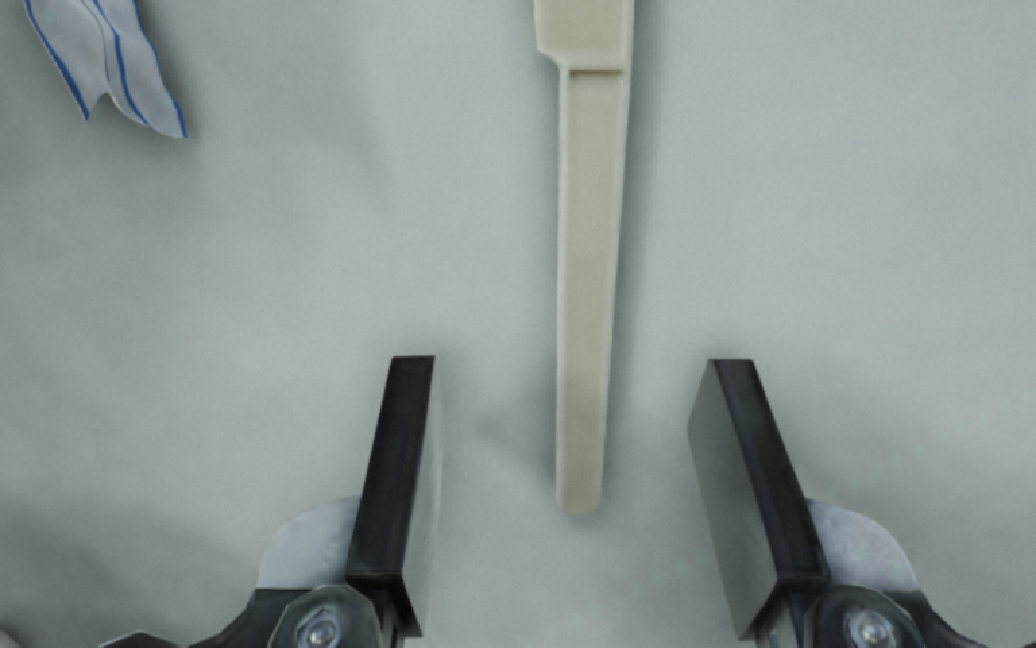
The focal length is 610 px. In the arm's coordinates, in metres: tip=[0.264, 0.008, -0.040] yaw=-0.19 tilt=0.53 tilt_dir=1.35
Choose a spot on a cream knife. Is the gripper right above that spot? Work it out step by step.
Cream knife: at (583, 159)
Where the gripper would land: (562, 368)
Error right in the image ≈ 0.003 m
Error up in the image ≈ 0.038 m
Image right, in the arm's axes = (cos(yaw), sin(yaw)) = (cos(-0.19), sin(-0.19)) = (0.982, -0.189)
Image up, in the arm's axes = (-sin(yaw), cos(yaw)) = (0.189, 0.982)
Move = error right · image right + error up · image up = 0.003 · (0.982, -0.189) + 0.038 · (0.189, 0.982) = (0.010, 0.037) m
New position = tip + move = (0.264, 0.008) + (0.010, 0.037) = (0.274, 0.045) m
Length of the move = √(0.010² + 0.037²) = 0.038 m
Lined up (within 0.02 m)? 0.038 ≥ 0.02, so no
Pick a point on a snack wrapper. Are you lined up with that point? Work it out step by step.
Snack wrapper: at (73, 31)
Where the gripper would land: (562, 368)
Error right in the image ≈ -0.071 m
Error up in the image ≈ 0.056 m
Image right, in the arm's axes = (cos(yaw), sin(yaw)) = (cos(-0.19), sin(-0.19)) = (0.982, -0.189)
Image up, in the arm's axes = (-sin(yaw), cos(yaw)) = (0.189, 0.982)
Move = error right · image right + error up · image up = -0.071 · (0.982, -0.189) + 0.056 · (0.189, 0.982) = (-0.059, 0.068) m
New position = tip + move = (0.264, 0.008) + (-0.059, 0.068) = (0.205, 0.076) m
Length of the move = √((-0.059)² + 0.068²) = 0.090 m
Lined up (within 0.02 m)? 0.090 ≥ 0.02, so no
